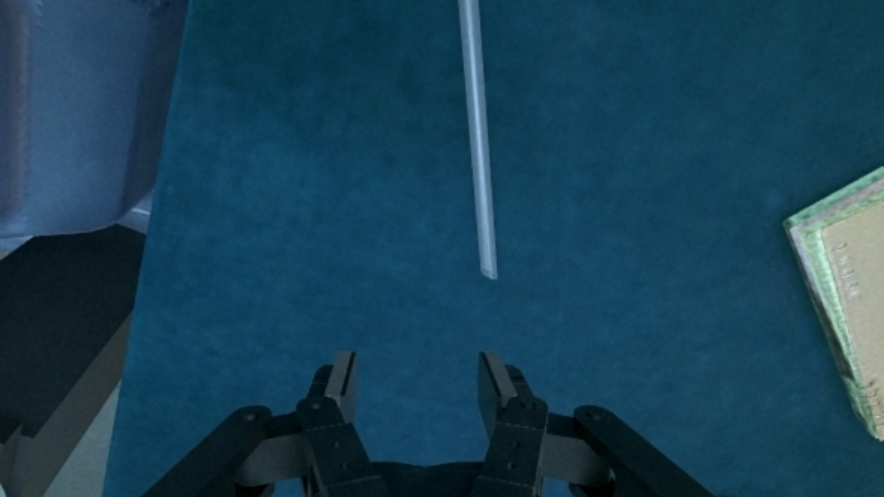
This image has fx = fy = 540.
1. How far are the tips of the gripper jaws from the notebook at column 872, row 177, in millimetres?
327
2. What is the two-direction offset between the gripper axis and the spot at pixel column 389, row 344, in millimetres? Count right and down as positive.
-16, 60
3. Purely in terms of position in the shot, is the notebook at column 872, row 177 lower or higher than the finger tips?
higher
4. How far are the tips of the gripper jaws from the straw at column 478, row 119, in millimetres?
164
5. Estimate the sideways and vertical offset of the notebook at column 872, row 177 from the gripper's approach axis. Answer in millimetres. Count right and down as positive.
285, -62
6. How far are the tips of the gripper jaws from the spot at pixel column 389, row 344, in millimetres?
186
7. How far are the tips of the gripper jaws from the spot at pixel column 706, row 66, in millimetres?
249
